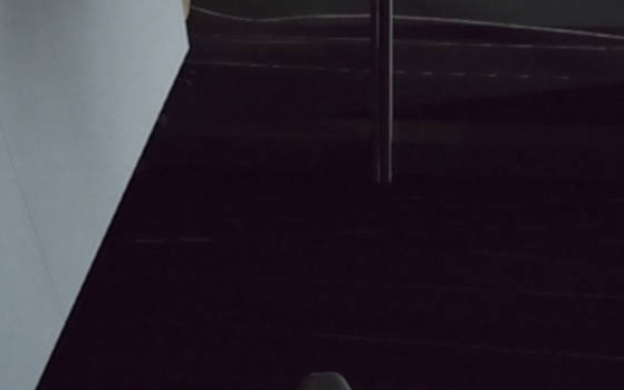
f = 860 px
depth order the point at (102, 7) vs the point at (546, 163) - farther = point at (546, 163)
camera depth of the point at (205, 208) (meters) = 1.9
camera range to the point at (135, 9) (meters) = 0.7
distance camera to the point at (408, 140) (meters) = 1.8
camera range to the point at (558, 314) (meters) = 1.6
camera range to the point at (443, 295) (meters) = 1.6
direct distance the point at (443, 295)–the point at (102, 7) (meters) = 1.1
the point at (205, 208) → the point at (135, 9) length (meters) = 1.2
